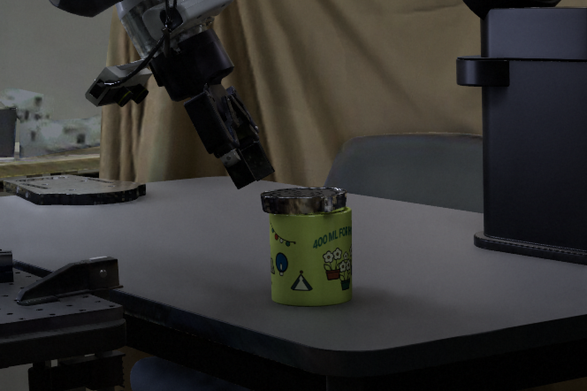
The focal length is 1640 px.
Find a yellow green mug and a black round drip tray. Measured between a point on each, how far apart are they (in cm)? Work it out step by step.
Yellow green mug: pixel (301, 278), depth ≈ 167.5 cm
Black round drip tray: pixel (327, 202), depth ≈ 166.2 cm
Difference in the image plane ≈ 8.2 cm
Depth difference = 167.5 − 166.2 = 1.3 cm
Total distance = √(difference in the image plane² + depth difference²) = √(8.2² + 1.3²) = 8.3 cm
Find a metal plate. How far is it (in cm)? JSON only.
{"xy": [102, 194], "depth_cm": 253.6}
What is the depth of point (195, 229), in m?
2.248
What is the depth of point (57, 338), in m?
1.484
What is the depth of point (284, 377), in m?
1.568
